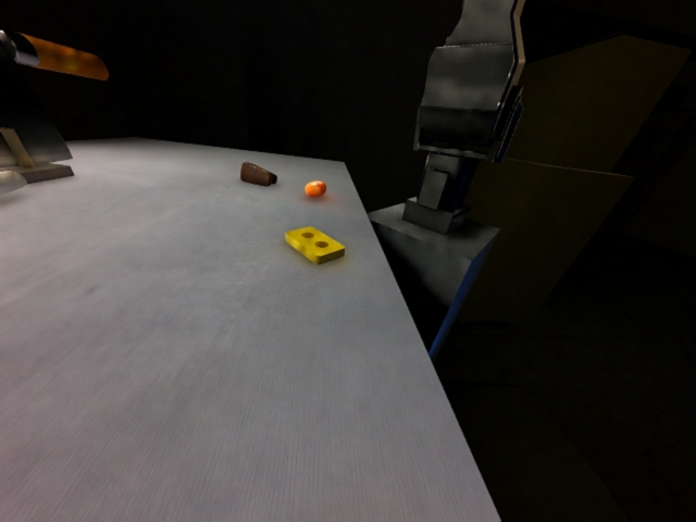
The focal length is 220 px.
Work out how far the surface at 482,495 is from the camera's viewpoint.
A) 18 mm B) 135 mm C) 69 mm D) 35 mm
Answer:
C
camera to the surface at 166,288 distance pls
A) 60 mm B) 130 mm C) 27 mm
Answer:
B
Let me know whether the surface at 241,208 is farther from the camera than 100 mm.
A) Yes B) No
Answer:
A
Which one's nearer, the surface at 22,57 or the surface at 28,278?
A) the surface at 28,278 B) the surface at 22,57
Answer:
A
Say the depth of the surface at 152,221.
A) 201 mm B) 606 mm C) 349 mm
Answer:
A
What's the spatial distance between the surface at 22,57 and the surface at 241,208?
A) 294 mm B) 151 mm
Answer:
A
